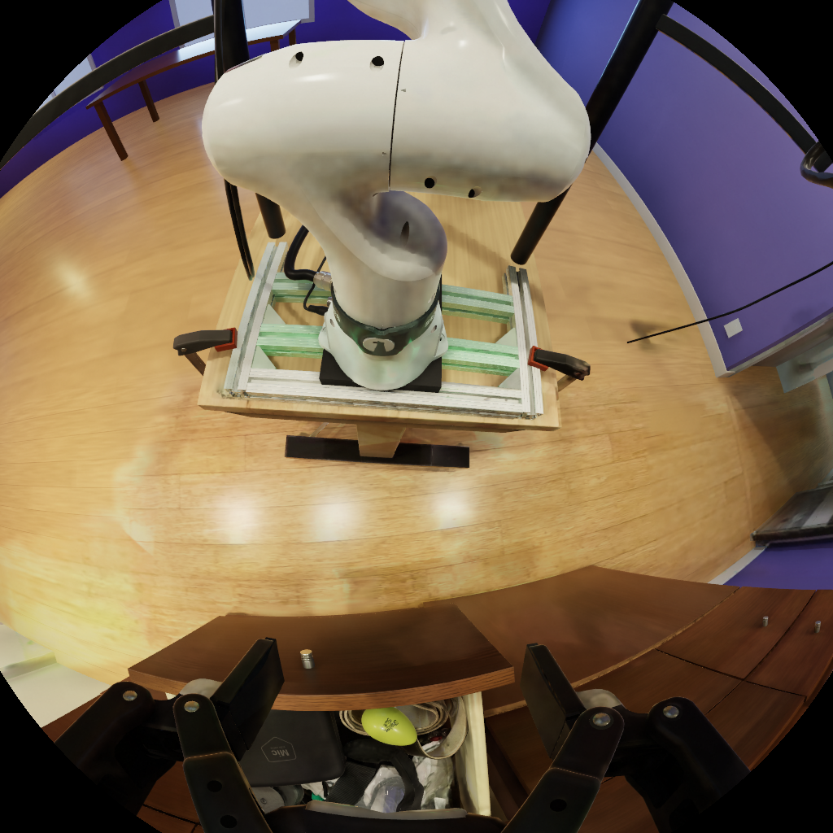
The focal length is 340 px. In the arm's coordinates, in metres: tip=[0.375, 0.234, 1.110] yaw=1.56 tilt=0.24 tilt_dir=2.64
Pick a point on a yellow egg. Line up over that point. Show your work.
Yellow egg: at (389, 721)
Spot straight below the gripper: (379, 524)
Error right in the picture ≈ -0.001 m
Error up in the picture ≈ -0.139 m
Picture right, in the arm's axes = (cos(yaw), sin(yaw)) = (cos(1.56), sin(1.56)) = (0.011, 1.000)
Picture up, in the arm's axes = (-sin(yaw), cos(yaw)) = (-1.000, 0.011)
Move = error right × picture right + error up × picture up = -0.001 × (0.011, 1.000) + (-0.139) × (-1.000, 0.011) = (0.139, -0.003) m
New position = tip + move = (0.375, 0.234) + (0.139, -0.003) = (0.514, 0.231) m
Distance to move = √(0.139² + (-0.003)²) = 0.139 m
Lined up already (within 0.02 m)? 0.139 ≥ 0.02, so no
